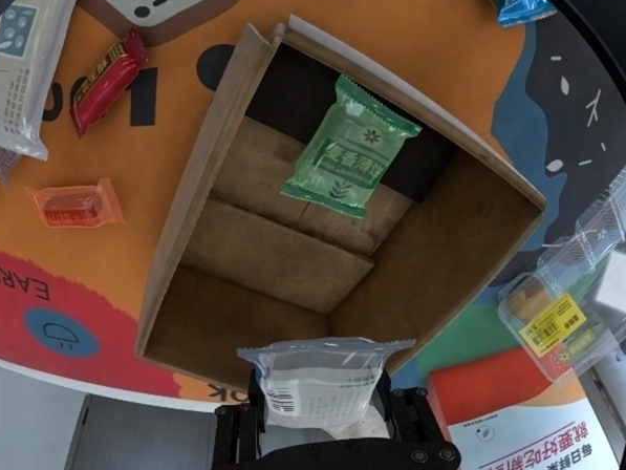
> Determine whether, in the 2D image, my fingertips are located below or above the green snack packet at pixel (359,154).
Below.
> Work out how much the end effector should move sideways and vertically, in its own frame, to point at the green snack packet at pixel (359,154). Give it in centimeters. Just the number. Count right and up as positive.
[+2.8, +10.7]
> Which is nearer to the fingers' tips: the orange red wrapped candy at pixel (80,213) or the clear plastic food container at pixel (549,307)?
orange red wrapped candy
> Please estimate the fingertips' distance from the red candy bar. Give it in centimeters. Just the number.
20.2
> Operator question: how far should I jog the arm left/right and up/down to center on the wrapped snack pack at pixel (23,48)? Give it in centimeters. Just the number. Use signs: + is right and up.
[-16.1, +17.6]
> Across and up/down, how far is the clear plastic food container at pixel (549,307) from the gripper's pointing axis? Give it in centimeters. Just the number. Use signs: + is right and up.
[+22.4, -2.1]
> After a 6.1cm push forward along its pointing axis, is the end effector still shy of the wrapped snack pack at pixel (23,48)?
No.
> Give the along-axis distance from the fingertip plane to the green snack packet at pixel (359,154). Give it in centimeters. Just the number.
6.1
